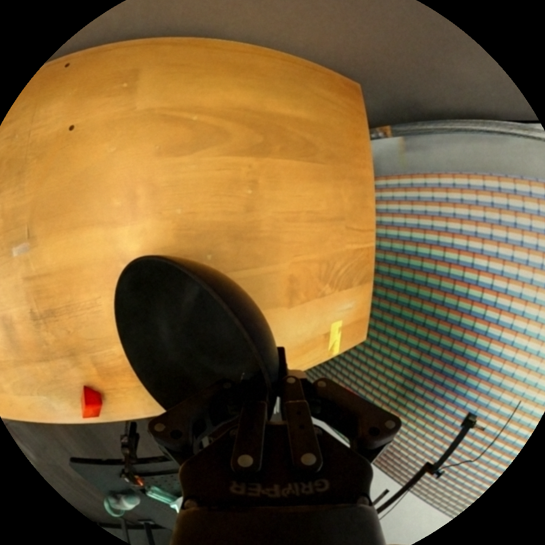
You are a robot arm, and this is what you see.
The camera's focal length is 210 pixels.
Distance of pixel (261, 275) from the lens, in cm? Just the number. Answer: 30.2
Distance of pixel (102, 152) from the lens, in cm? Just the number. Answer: 16.7
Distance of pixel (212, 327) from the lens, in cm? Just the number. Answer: 19.5
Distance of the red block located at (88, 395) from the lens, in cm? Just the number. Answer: 19.0
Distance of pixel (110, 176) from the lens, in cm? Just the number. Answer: 18.1
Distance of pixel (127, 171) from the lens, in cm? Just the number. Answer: 19.0
